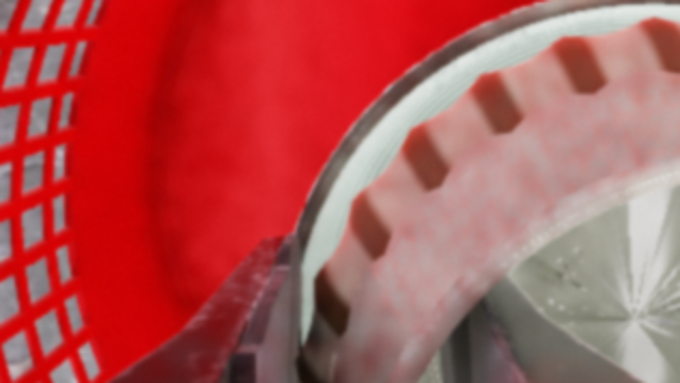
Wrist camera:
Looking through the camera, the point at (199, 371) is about 9.6 centimetres away.
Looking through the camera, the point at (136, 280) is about 22.2 centimetres away.
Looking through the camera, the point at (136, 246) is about 22.3 centimetres away.
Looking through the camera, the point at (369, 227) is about 12.9 centimetres away.
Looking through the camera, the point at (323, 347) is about 13.4 centimetres away.
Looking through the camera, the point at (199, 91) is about 22.3 centimetres away.
